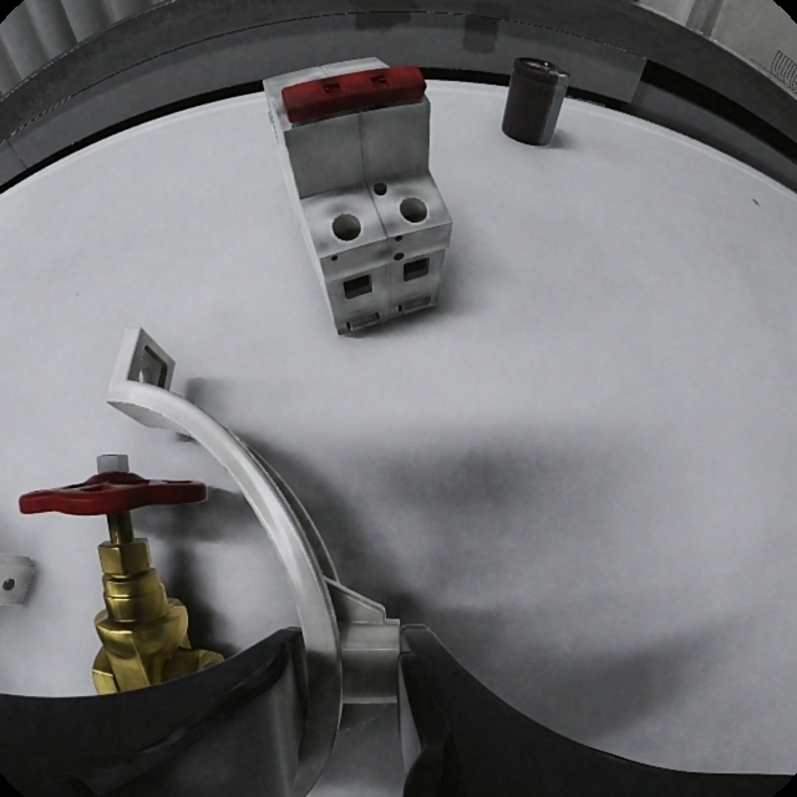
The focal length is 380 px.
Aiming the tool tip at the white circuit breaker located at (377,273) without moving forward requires 0.3 centimetres to the right and 9.1 centimetres up.
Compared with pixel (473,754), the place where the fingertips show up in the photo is higher.
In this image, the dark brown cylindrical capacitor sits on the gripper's right.
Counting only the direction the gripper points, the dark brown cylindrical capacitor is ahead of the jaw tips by 4.7 centimetres.
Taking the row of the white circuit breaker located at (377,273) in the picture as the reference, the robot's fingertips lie below it.
